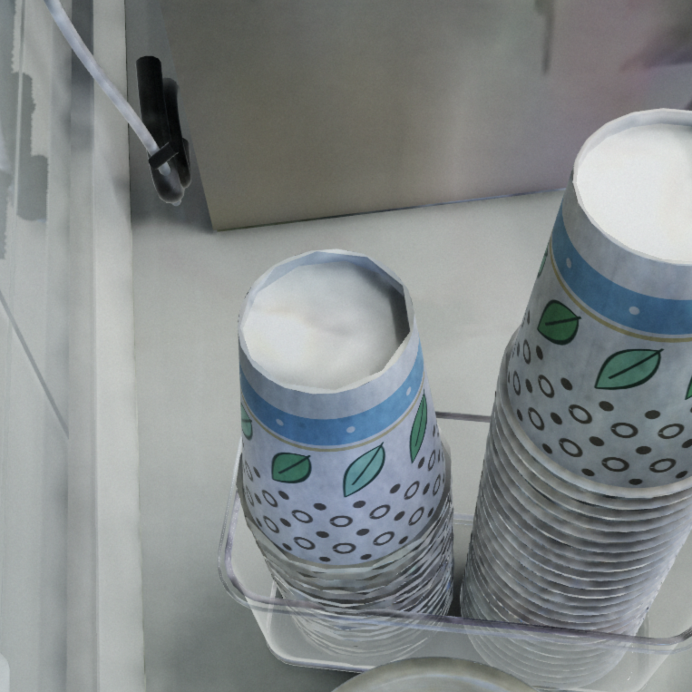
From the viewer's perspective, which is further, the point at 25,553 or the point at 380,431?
the point at 25,553

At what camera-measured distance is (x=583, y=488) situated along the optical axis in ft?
1.379

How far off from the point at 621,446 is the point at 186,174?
433 millimetres

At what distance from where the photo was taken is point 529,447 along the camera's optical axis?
421 millimetres

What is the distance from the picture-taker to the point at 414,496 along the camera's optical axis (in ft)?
1.487

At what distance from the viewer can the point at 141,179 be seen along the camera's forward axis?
0.807 meters

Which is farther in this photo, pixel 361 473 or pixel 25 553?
pixel 25 553

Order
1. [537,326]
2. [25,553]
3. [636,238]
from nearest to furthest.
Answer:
[636,238], [537,326], [25,553]

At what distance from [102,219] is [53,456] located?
0.603 ft

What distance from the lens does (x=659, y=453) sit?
0.395 metres

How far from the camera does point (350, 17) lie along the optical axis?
0.645 metres

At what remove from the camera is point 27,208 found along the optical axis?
549 millimetres

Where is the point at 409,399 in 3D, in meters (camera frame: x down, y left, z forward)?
(0.018, -0.022, 0.411)

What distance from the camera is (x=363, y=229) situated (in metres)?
0.774

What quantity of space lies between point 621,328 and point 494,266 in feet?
1.321

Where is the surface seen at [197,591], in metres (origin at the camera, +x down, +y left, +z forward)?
(0.132, 0.080, 0.642)

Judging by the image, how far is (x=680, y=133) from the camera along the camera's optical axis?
0.359 meters

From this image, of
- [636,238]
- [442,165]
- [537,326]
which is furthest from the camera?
[442,165]

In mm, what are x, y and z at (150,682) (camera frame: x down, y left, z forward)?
(173, 101, 615)

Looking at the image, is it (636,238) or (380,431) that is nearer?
(636,238)

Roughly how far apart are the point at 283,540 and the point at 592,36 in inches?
14.31

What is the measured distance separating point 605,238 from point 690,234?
0.085 ft

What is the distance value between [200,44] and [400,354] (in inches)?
12.64
